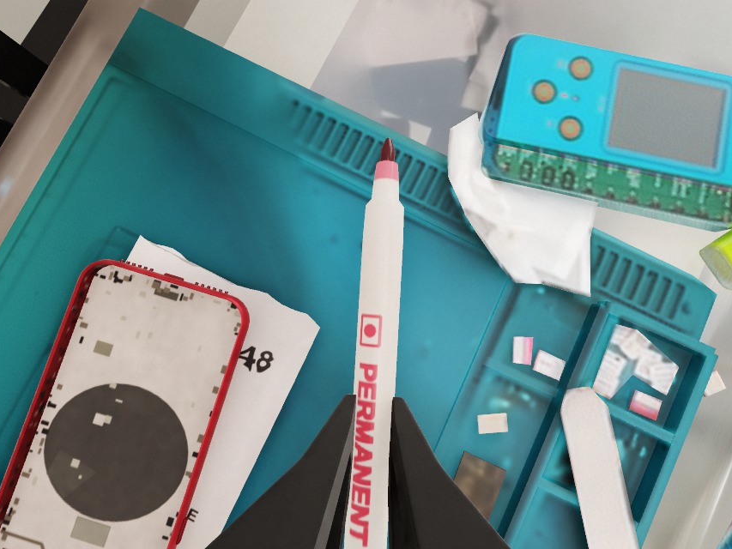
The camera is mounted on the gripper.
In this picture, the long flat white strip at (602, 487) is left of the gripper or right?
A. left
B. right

B.

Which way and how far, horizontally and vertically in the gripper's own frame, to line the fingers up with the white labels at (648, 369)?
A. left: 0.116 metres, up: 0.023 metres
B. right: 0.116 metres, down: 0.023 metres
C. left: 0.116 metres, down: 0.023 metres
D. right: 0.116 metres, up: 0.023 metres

B.

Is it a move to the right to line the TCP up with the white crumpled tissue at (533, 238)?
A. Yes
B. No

A.

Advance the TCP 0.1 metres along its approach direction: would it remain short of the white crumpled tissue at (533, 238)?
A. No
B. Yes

A.

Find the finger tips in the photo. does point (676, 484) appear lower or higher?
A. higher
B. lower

B.

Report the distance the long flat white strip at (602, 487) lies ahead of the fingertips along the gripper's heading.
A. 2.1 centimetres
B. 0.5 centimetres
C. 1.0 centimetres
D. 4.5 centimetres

A.

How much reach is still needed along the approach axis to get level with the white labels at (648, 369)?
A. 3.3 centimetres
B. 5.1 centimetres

B.

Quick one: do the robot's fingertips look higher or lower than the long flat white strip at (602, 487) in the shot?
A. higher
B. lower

A.

